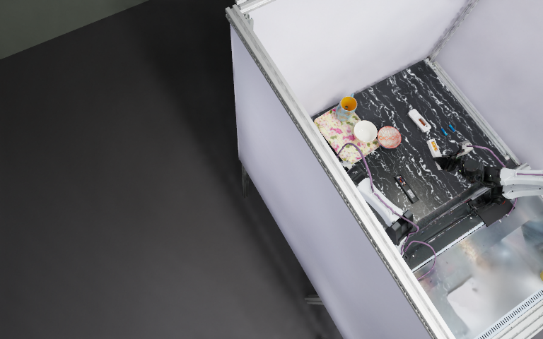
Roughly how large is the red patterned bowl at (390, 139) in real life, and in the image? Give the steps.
Physical size ≈ 11.2 cm
Opposite edges: (389, 126), (389, 149)
Apparent size = 149 − 126 = 23 px
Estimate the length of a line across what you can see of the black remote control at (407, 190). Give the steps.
Physical size ≈ 15.2 cm
Opposite edges: (397, 175), (415, 201)
Apparent size = √((415 − 397)² + (201 − 175)²) = 32 px
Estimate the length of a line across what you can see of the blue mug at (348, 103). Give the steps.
Physical size ≈ 14.7 cm
Opposite edges: (340, 120), (353, 93)
Apparent size = √((353 − 340)² + (120 − 93)²) = 30 px
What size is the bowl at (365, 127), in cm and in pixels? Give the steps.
Physical size ≈ 11.5 cm
Opposite edges: (353, 132), (377, 132)
Apparent size = 377 − 353 = 24 px
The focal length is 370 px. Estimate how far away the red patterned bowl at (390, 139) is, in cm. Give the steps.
Distance from the camera = focal length × physical size / apparent size = 370 × 11.2 / 23 = 180.2 cm
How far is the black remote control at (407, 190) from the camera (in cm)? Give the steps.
Distance from the camera = focal length × physical size / apparent size = 370 × 15.2 / 32 = 175.8 cm
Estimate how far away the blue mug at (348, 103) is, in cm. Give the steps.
Distance from the camera = focal length × physical size / apparent size = 370 × 14.7 / 30 = 181.3 cm
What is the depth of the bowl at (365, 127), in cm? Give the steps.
Distance from the camera = focal length × physical size / apparent size = 370 × 11.5 / 24 = 177.3 cm
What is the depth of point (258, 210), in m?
2.472
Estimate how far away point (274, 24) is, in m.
1.055
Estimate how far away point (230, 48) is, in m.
2.885
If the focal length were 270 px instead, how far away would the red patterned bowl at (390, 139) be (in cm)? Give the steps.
Distance from the camera = focal length × physical size / apparent size = 270 × 11.2 / 23 = 131.5 cm
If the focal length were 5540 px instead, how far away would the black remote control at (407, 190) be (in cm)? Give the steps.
Distance from the camera = focal length × physical size / apparent size = 5540 × 15.2 / 32 = 2631.5 cm
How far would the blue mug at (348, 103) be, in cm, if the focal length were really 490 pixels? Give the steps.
Distance from the camera = focal length × physical size / apparent size = 490 × 14.7 / 30 = 240.1 cm
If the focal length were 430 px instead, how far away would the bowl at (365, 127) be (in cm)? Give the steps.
Distance from the camera = focal length × physical size / apparent size = 430 × 11.5 / 24 = 206.0 cm
